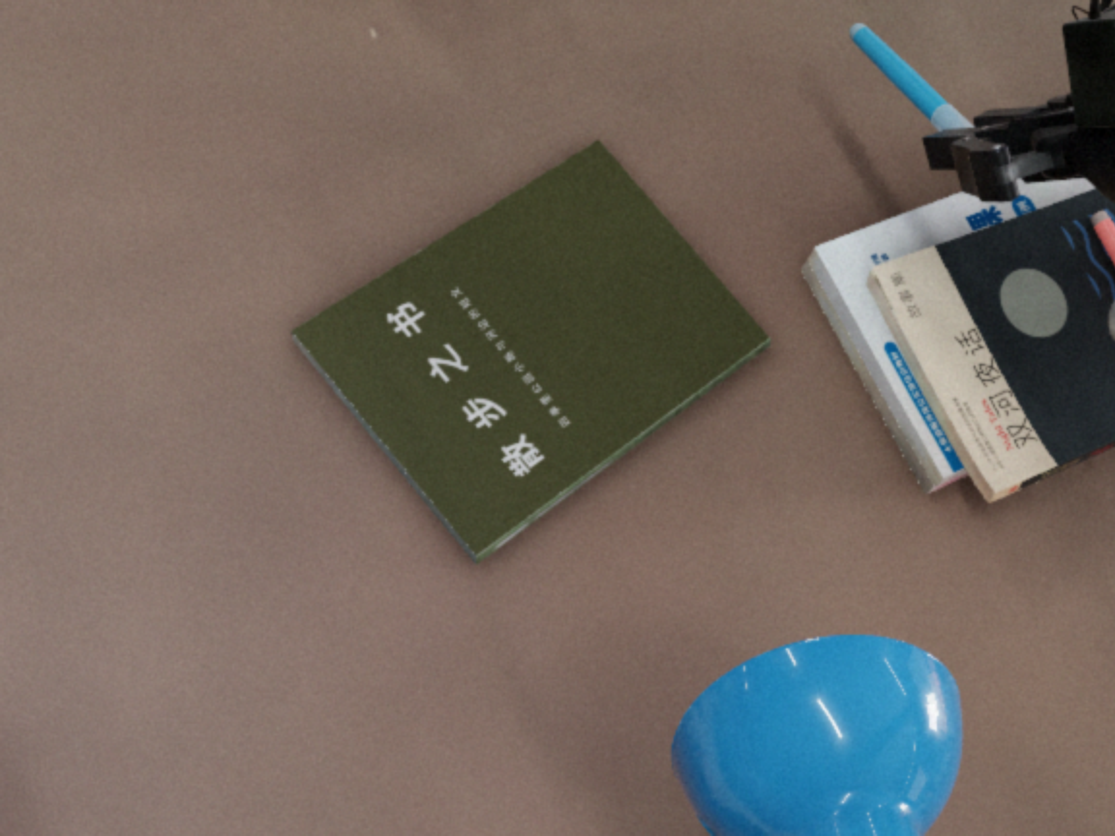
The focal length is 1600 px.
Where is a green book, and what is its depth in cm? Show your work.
Location: (602, 347)
Edges: (451, 232), (619, 456)
Span in pixels = √((619 − 451)² + (456 − 232)²) = 280 px
Actual span ≈ 17.4 cm
Distance = focal length × actual span / span in pixels = 1600 × 17.4 / 280 = 99.4 cm
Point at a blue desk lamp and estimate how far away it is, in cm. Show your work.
Location: (879, 757)
Edges: (676, 735), (962, 735)
Span in pixels = 962 − 676 = 286 px
Actual span ≈ 10.7 cm
Distance = focal length × actual span / span in pixels = 1600 × 10.7 / 286 = 59.9 cm
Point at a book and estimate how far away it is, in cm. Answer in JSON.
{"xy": [893, 428], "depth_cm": 102.8}
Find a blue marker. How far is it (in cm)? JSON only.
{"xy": [868, 39], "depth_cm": 96.4}
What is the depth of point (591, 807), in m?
0.894
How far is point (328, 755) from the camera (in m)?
0.864
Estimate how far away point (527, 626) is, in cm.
92.1
